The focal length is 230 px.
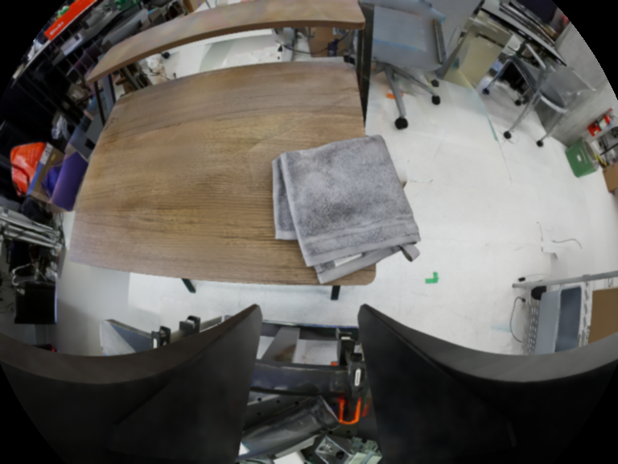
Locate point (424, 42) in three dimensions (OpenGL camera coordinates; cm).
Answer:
(51.6, 84.7, -69.6)

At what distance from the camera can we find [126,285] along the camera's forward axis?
98.5 centimetres

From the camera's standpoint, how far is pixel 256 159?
0.345 metres

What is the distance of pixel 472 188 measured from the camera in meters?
1.088

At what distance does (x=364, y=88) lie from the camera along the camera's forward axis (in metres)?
0.421

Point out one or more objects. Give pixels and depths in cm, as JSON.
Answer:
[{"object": "gray towel", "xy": [340, 217], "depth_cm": 29.8}]

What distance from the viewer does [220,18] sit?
0.918 feet

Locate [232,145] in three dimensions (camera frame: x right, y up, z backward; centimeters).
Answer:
(-12.8, 14.4, -35.2)

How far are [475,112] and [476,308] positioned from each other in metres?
1.355

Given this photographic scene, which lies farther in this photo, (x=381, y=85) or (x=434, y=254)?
(x=381, y=85)

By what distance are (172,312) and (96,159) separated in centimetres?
84.3

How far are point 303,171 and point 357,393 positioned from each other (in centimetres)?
29.2

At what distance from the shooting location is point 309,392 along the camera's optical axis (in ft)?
0.862

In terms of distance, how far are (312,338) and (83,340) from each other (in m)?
1.553

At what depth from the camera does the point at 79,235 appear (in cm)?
32.0

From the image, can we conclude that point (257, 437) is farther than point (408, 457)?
Yes

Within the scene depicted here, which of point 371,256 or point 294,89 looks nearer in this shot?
point 371,256

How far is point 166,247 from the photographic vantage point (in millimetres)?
314
